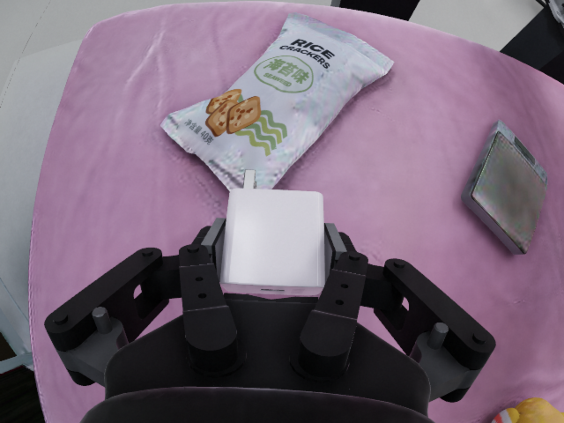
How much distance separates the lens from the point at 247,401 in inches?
1.07

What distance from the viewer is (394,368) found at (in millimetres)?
61

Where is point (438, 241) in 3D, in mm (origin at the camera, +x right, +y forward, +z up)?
(146, 242, -28)

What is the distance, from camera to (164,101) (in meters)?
0.254

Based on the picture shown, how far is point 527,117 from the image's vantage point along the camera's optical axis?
271 mm

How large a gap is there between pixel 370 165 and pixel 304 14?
19.2cm

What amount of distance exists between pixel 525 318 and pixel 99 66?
1.880ft

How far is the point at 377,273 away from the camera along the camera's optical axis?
0.112 metres

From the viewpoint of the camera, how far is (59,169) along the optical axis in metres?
0.240

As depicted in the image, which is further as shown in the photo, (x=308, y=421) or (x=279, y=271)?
(x=279, y=271)

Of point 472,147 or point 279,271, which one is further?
point 472,147

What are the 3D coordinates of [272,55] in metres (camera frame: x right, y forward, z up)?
(-0.008, 0.231, 0.138)

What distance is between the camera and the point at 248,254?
0.441 ft

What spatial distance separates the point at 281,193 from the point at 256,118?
9.9 cm

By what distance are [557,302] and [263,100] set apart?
420 millimetres

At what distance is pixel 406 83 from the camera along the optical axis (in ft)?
0.873

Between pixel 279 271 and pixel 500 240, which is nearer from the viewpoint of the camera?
pixel 279 271

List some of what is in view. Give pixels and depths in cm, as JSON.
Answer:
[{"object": "digital kitchen scale", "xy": [505, 182], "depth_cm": 23.4}, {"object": "white power adapter", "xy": [270, 254], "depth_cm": 13.5}, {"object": "white snack bag", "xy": [315, 94], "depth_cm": 22.0}]
